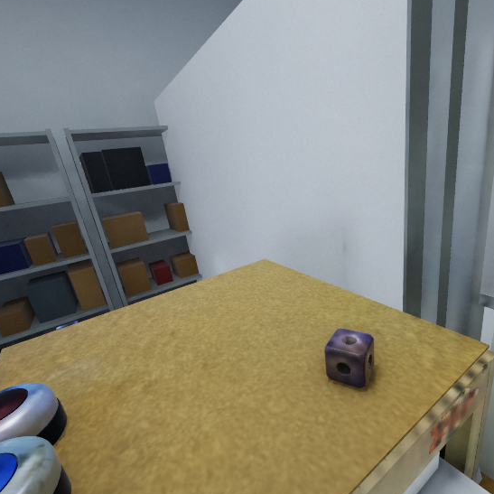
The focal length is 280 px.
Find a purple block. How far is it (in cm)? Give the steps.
Pixel: (356, 358)
Endpoints: (343, 383), (355, 330)
Size in the image = √((355 - 343)² + (383 - 330)²) = 54 px
Real size ≈ 4.6 cm
Depth = focal length · real size / size in the image = 280 · 4.6 / 54 = 23.9 cm
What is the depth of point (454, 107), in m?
0.261
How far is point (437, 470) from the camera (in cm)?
27.1
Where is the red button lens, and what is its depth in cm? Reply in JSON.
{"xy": [6, 404], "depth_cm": 21.4}
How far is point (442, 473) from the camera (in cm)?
26.8
